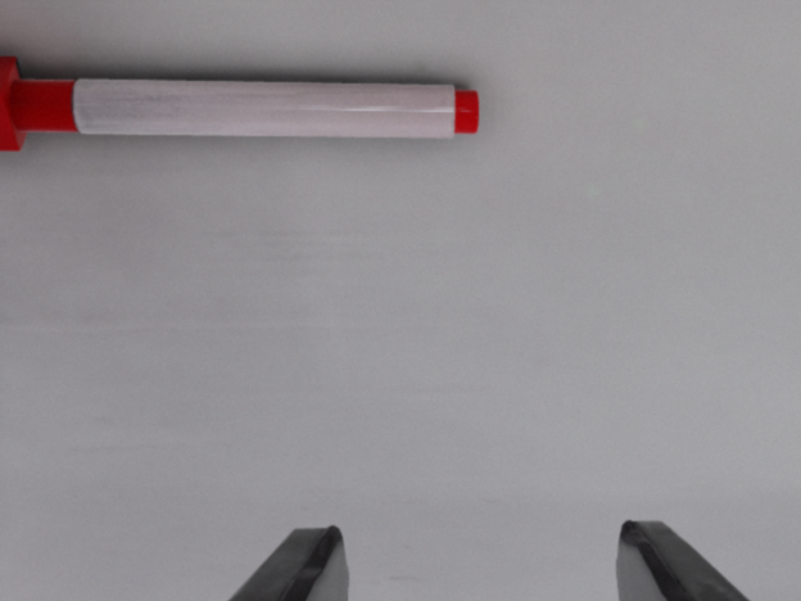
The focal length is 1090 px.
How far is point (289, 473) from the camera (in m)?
0.291
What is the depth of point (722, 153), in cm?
21.8
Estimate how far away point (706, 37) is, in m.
0.199
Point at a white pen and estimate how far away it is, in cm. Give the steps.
Position in the image: (90, 107)
Endpoints: (70, 106), (478, 111)
Size in the image = √((478 - 70)² + (111 - 106)²) = 408 px
Physical size ≈ 7.2 cm
Depth = focal length · physical size / size in the image = 1090 · 7.2 / 408 = 19.2 cm
